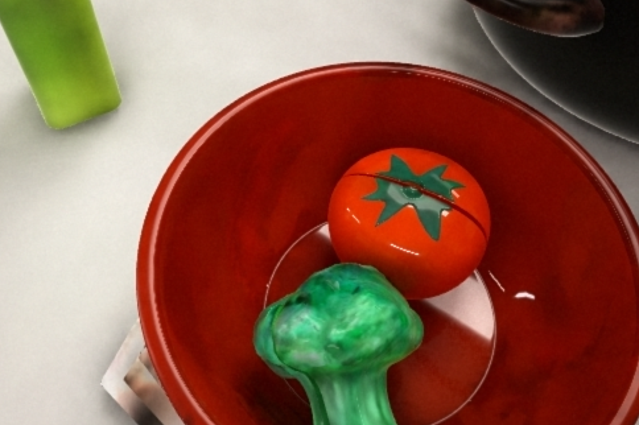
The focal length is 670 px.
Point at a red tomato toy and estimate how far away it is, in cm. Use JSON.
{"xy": [392, 227], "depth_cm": 22.6}
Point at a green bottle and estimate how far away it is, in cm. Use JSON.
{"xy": [67, 83], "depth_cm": 29.9}
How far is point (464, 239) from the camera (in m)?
0.227
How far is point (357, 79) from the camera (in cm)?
25.9
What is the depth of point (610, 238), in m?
0.225
